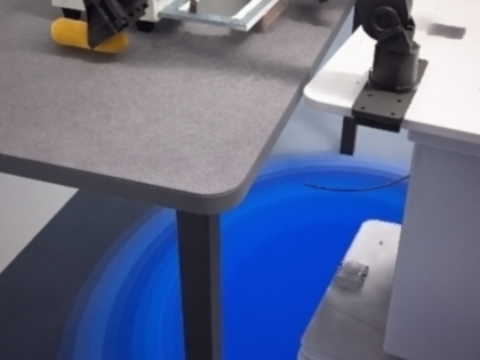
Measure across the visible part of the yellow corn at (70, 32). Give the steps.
Physical size ≈ 3.8 cm
Edge pixels: (69, 44), (73, 20)
Apparent size = √((73 - 69)² + (44 - 20)²) = 24 px
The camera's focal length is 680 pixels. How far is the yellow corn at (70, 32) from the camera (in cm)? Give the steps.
Distance from the camera = focal length · physical size / apparent size = 680 · 3.8 / 24 = 107.7 cm
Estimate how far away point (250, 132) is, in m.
0.882
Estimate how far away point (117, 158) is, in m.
0.826
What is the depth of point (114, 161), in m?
0.820
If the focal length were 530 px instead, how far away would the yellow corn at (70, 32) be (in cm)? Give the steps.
Distance from the camera = focal length · physical size / apparent size = 530 · 3.8 / 24 = 83.9 cm
